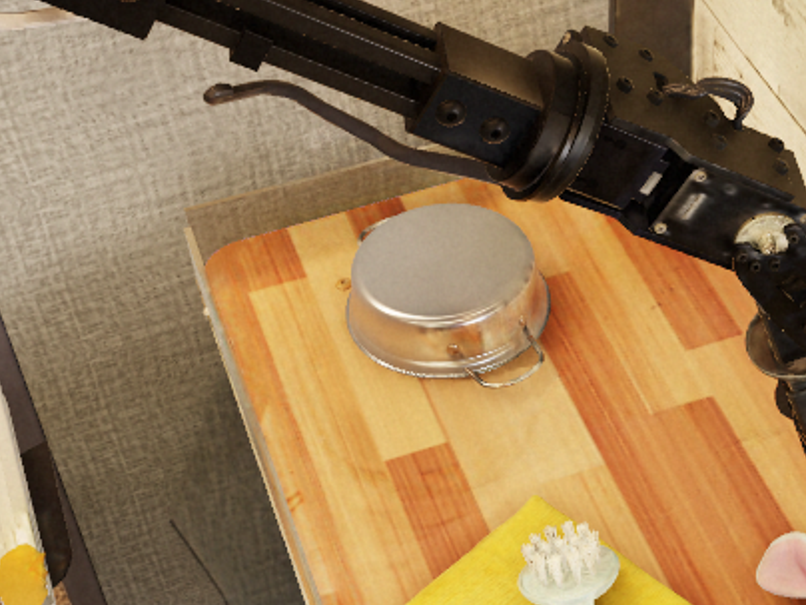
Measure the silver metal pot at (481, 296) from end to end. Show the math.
True size ~ 9.3 cm
Endpoints: (351, 278), (550, 306)
Size in the image = sqrt((550 - 351)**2 + (306 - 278)**2) = 201 px
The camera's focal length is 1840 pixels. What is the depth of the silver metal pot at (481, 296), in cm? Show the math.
Depth = focal length * true size / size in the image = 1840 * 9.3 / 201 = 85.1 cm
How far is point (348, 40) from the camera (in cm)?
50.4
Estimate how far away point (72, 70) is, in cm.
85.9
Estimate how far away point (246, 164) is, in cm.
92.5
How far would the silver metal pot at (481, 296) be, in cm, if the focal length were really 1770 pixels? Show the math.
Depth = focal length * true size / size in the image = 1770 * 9.3 / 201 = 81.9 cm
